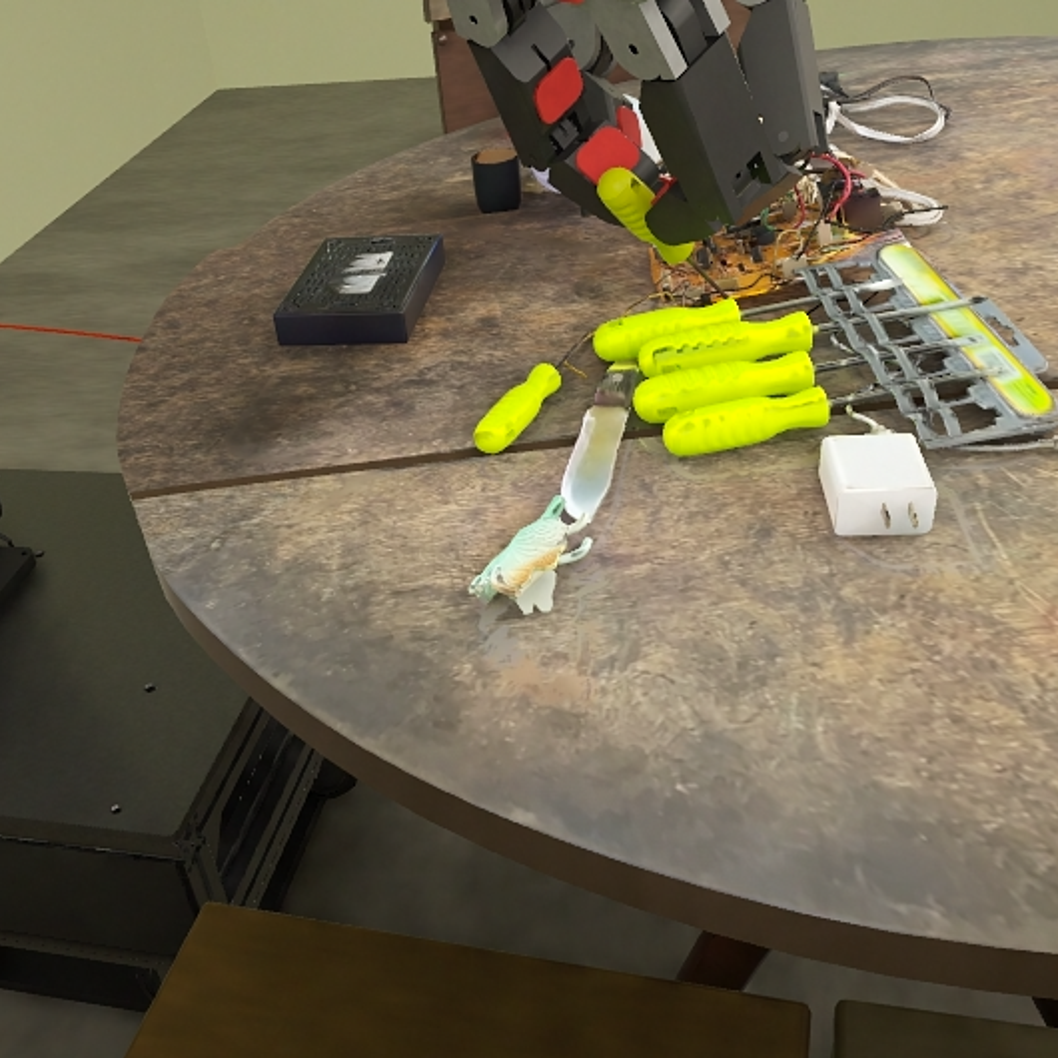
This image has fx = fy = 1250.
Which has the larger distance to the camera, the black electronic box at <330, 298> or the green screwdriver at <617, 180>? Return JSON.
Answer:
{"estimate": "black electronic box"}
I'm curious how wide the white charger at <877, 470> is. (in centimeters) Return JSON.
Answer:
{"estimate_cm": 5.5}
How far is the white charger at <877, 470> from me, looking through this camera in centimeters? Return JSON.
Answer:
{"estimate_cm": 62.3}
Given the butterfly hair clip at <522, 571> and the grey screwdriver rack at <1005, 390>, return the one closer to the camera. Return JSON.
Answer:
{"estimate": "butterfly hair clip"}
